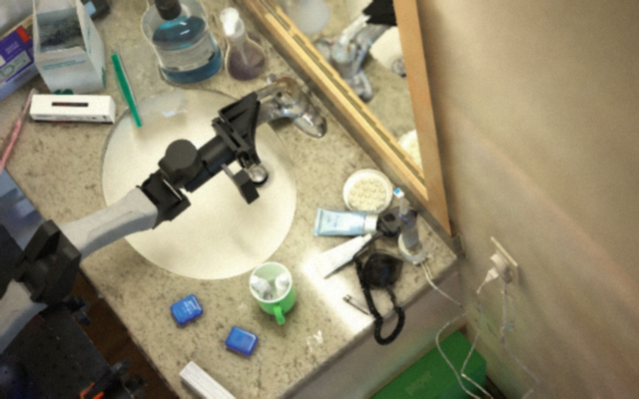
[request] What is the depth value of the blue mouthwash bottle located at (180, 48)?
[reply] 318 centimetres.
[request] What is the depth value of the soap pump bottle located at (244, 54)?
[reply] 324 centimetres.
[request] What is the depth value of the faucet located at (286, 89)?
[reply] 316 centimetres.
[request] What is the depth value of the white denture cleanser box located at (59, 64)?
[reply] 322 centimetres.
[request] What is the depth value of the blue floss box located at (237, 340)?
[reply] 309 centimetres.
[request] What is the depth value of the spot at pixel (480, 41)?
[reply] 218 centimetres.
